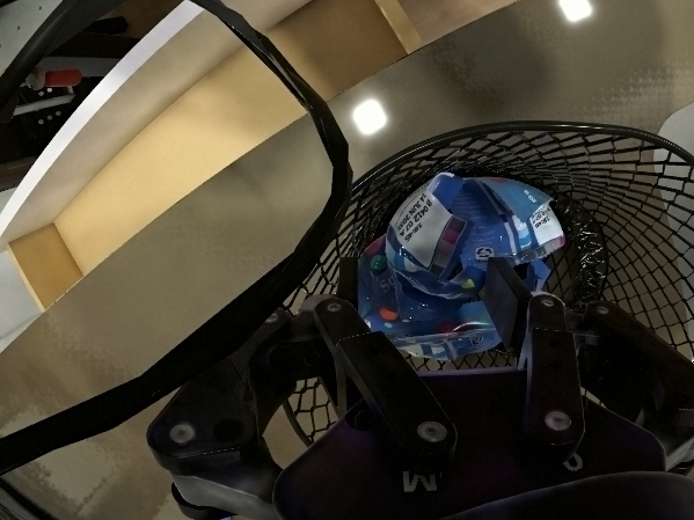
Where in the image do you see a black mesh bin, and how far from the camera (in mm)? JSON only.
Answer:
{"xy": [367, 181], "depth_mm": 118}

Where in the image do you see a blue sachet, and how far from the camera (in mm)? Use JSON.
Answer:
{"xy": [437, 240], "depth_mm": 145}

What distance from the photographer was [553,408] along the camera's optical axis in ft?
0.237

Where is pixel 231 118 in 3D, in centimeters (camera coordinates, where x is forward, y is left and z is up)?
(39.9, 12.2, 14.7)

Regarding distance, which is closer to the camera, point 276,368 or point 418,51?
point 276,368

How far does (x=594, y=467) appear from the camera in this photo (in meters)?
0.063

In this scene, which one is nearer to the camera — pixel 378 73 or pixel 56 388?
pixel 378 73

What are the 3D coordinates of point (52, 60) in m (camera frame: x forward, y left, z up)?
(0.428, 0.422, 0.278)

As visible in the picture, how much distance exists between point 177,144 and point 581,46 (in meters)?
0.402

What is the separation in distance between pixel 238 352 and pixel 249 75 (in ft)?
1.173

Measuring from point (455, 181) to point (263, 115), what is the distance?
0.272 meters

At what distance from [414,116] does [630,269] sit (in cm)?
16.6

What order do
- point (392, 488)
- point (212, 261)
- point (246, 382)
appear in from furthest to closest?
point (212, 261) → point (246, 382) → point (392, 488)

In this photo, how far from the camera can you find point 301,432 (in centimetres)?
16.0

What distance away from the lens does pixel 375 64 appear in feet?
1.160

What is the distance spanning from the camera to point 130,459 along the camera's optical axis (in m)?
0.397

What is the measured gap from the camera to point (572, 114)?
0.191 meters

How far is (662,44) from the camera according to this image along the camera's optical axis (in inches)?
6.39

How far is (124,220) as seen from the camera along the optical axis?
473 millimetres
